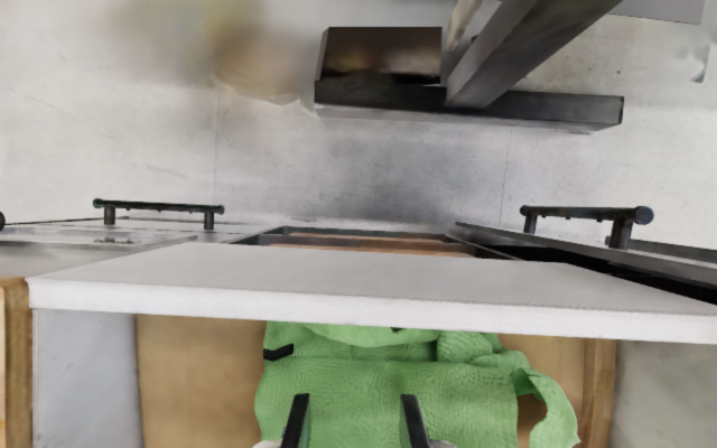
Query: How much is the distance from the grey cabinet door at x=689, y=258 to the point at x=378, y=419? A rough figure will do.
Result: Around 13 in, point to point.
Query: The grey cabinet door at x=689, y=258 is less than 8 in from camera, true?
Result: no
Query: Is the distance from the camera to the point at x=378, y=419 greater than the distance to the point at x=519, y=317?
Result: yes
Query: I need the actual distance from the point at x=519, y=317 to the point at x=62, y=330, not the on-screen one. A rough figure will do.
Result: They're about 9 in apart.
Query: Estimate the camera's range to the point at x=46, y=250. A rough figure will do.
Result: Around 11 in.
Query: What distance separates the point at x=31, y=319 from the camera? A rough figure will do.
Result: 6 in, roughly.
